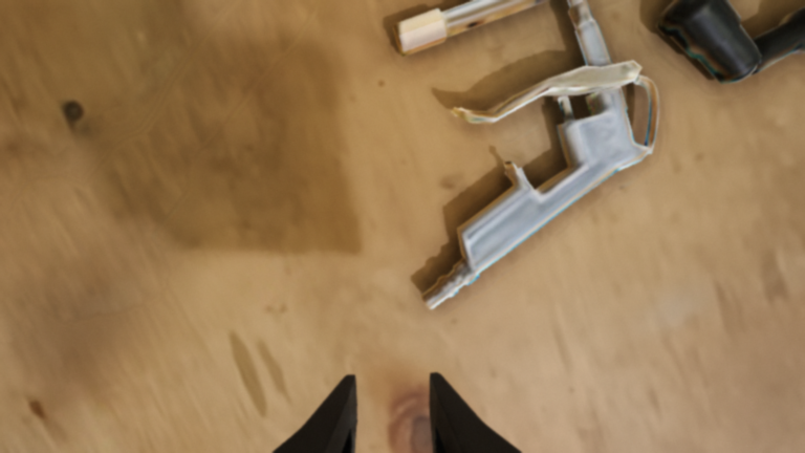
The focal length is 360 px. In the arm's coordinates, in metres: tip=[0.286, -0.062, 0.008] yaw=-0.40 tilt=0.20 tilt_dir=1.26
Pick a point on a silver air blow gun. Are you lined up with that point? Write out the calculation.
Silver air blow gun: at (508, 216)
Where the gripper would land: (394, 319)
Gap right in the image: about 0.049 m
Gap up in the image: about 0.050 m
Image right, in the arm's axes = (cos(yaw), sin(yaw)) = (cos(-0.40), sin(-0.40)) = (0.921, -0.389)
Image up, in the arm's axes = (-sin(yaw), cos(yaw)) = (0.389, 0.921)
Move = gap right * image right + gap up * image up = 0.049 * (0.921, -0.389) + 0.050 * (0.389, 0.921) = (0.065, 0.027) m
Target = tip + move = (0.286, -0.062) + (0.065, 0.027) = (0.351, -0.035) m
Length of the move = sqrt(0.065^2 + 0.027^2) = 0.070 m
Lined up (within 0.02 m)? 0.070 >= 0.02, so no
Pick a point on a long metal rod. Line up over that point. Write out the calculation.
Long metal rod: at (425, 26)
Where the gripper would land: (394, 319)
Gap right in the image: about 0.014 m
Gap up in the image: about 0.128 m
Image right, in the arm's axes = (cos(yaw), sin(yaw)) = (cos(-0.40), sin(-0.40)) = (0.921, -0.389)
Image up, in the arm's axes = (-sin(yaw), cos(yaw)) = (0.389, 0.921)
Move = gap right * image right + gap up * image up = 0.014 * (0.921, -0.389) + 0.128 * (0.389, 0.921) = (0.063, 0.112) m
Target = tip + move = (0.286, -0.062) + (0.063, 0.112) = (0.349, 0.050) m
Length of the move = sqrt(0.063^2 + 0.112^2) = 0.129 m
Already lined up (within 0.02 m)? 0.129 >= 0.02, so no
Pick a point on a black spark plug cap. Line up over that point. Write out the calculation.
Black spark plug cap: at (733, 62)
Where the gripper would land: (394, 319)
Gap right in the image: about 0.141 m
Gap up in the image: about 0.113 m
Image right, in the arm's axes = (cos(yaw), sin(yaw)) = (cos(-0.40), sin(-0.40)) = (0.921, -0.389)
Image up, in the arm's axes = (-sin(yaw), cos(yaw)) = (0.389, 0.921)
Move = gap right * image right + gap up * image up = 0.141 * (0.921, -0.389) + 0.113 * (0.389, 0.921) = (0.174, 0.049) m
Target = tip + move = (0.286, -0.062) + (0.174, 0.049) = (0.460, -0.013) m
Length of the move = sqrt(0.174^2 + 0.049^2) = 0.181 m
Already lined up (within 0.02 m)? 0.181 >= 0.02, so no
